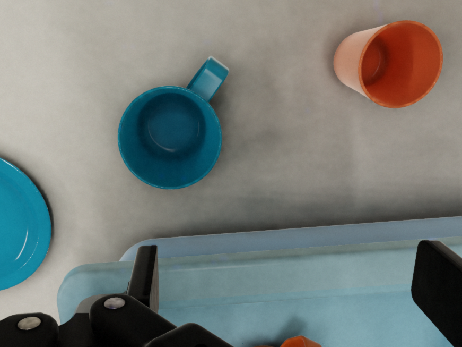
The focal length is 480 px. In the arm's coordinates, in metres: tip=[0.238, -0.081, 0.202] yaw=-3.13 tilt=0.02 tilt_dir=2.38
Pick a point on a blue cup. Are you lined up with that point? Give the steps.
Blue cup: pixel (163, 127)
Going straight down, the gripper lands at: (235, 157)
Offset right in the picture ≈ -0.046 m
Offset up in the picture ≈ 0.021 m
Picture right, in the arm's axes = (cos(yaw), sin(yaw)) = (cos(-3.13), sin(-3.13)) = (-1.000, -0.012)
Picture up, in the arm's axes = (-sin(yaw), cos(yaw)) = (0.012, -1.000)
Move = offset right × picture right + offset up × picture up = -0.046 × (-1.000, -0.012) + 0.021 × (0.012, -1.000) = (0.046, -0.020) m
Target = tip + move = (0.238, -0.081) + (0.046, -0.020) = (0.284, -0.101) m
Distance to move = √(0.046² + (-0.020)²) = 0.050 m
Lined up (within 0.02 m)? 0.050 ≥ 0.02, so no
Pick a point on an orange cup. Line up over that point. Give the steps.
Orange cup: pixel (368, 62)
Going straight down, the gripper lands at: (235, 157)
Offset right in the picture ≈ 0.077 m
Offset up in the picture ≈ 0.058 m
Picture right, in the arm's axes = (cos(yaw), sin(yaw)) = (cos(-3.13), sin(-3.13)) = (-1.000, -0.012)
Picture up, in the arm's axes = (-sin(yaw), cos(yaw)) = (0.012, -1.000)
Move = offset right × picture right + offset up × picture up = 0.077 × (-1.000, -0.012) + 0.058 × (0.012, -1.000) = (-0.076, -0.059) m
Target = tip + move = (0.238, -0.081) + (-0.076, -0.059) = (0.162, -0.140) m
Distance to move = √((-0.076)² + (-0.059)²) = 0.096 m
Already lined up (within 0.02 m)? 0.096 ≥ 0.02, so no
